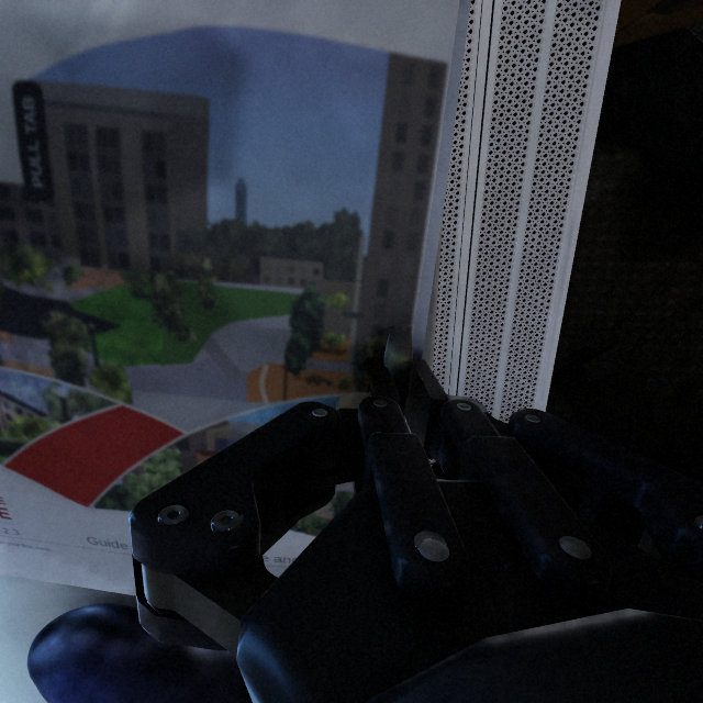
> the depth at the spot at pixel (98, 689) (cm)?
23.1 centimeters
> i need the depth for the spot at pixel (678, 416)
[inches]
39.8 inches
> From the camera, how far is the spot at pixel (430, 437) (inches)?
5.5 inches
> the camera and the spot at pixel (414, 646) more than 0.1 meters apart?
no
